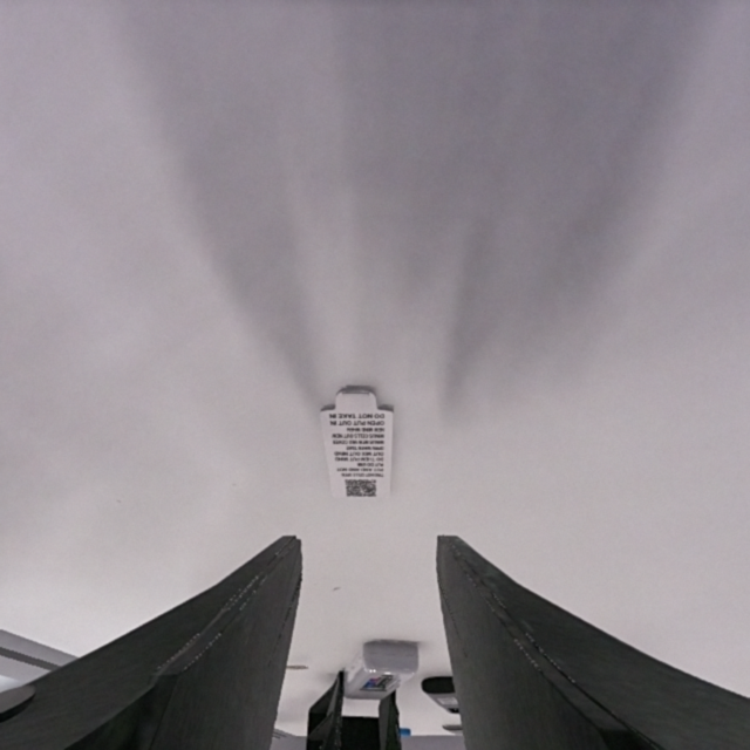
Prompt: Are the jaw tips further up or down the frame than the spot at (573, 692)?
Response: Up.

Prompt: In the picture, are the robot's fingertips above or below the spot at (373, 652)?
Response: Above.

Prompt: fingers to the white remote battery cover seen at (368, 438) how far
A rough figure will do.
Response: 0.04 m.

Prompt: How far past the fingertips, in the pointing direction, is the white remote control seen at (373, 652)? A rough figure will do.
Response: 0.07 m.

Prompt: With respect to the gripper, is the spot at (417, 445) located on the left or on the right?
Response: Right.

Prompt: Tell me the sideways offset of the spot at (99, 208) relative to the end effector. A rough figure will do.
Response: Left by 0.06 m.

